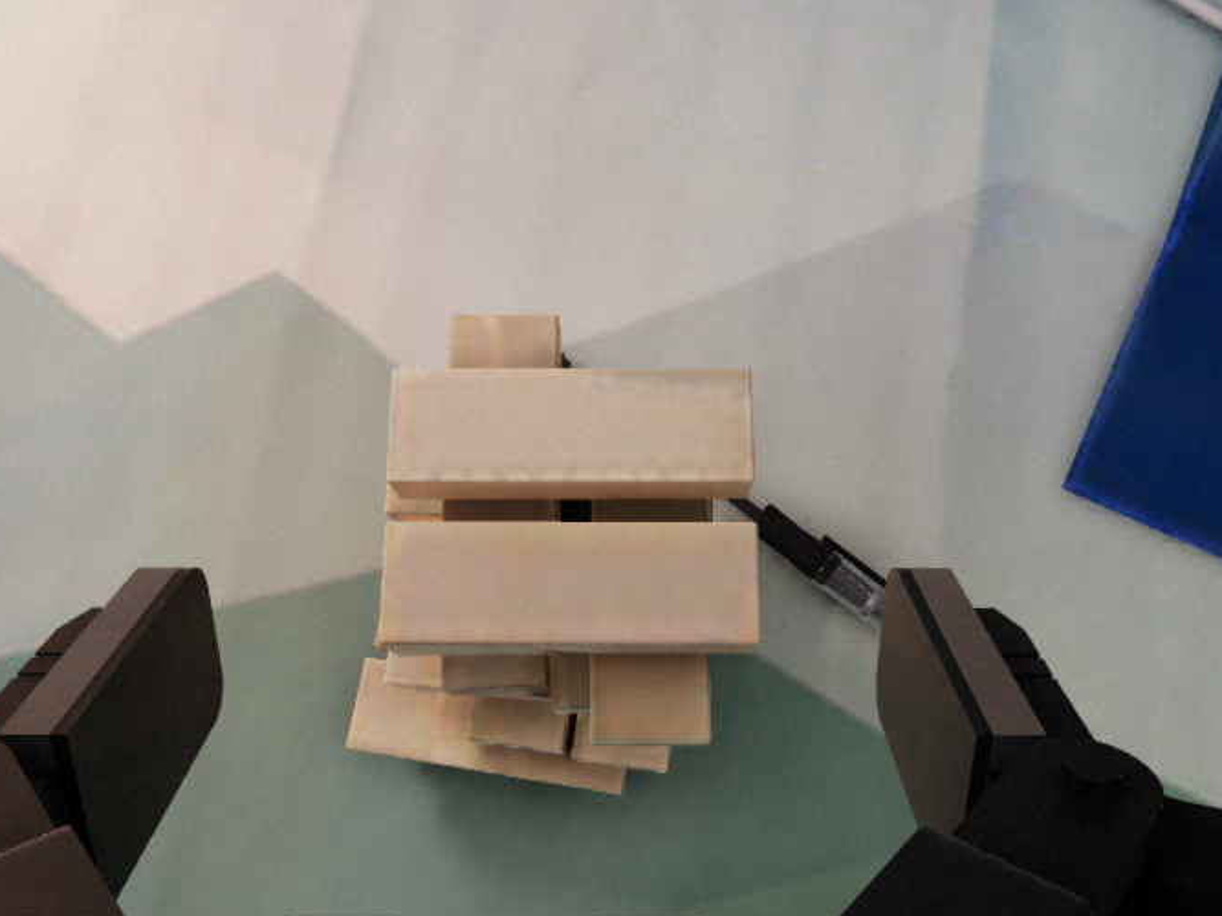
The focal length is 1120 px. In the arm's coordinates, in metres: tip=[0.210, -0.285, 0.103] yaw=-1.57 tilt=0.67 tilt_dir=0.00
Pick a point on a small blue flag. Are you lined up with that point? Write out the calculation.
Small blue flag: at (1197, 444)
Going straight down, the gripper lands at: (578, 683)
Offset right in the picture ~ 0.191 m
Offset up in the picture ~ 0.082 m
Picture right, in the arm's axes = (cos(yaw), sin(yaw)) = (cos(-1.57), sin(-1.57)) = (0.001, -1.000)
Picture up, in the arm's axes = (-sin(yaw), cos(yaw)) = (1.000, 0.001)
Move = offset right * picture right + offset up * picture up = 0.191 * (0.001, -1.000) + 0.082 * (1.000, 0.001) = (0.082, -0.191) m
Target = tip + move = (0.210, -0.285) + (0.082, -0.191) = (0.292, -0.476) m
Length of the move = sqrt(0.082**2 + (-0.191)**2) = 0.208 m
Lined up (within 0.02 m)? 0.208 >= 0.02, so no
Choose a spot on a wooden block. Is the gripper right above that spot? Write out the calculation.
Wooden block: at (517, 414)
Going straight down, the gripper lands at: (578, 683)
Offset right in the picture ~ -0.012 m
Offset up in the picture ~ 0.051 m
Picture right, in the arm's axes = (cos(yaw), sin(yaw)) = (cos(-1.57), sin(-1.57)) = (0.001, -1.000)
Picture up, in the arm's axes = (-sin(yaw), cos(yaw)) = (1.000, 0.001)
Move = offset right * picture right + offset up * picture up = -0.012 * (0.001, -1.000) + 0.051 * (1.000, 0.001) = (0.051, 0.012) m
Target = tip + move = (0.210, -0.285) + (0.051, 0.012) = (0.261, -0.273) m
Length of the move = sqrt(0.051**2 + 0.012**2) = 0.052 m
Lined up (within 0.02 m)? 0.052 >= 0.02, so no
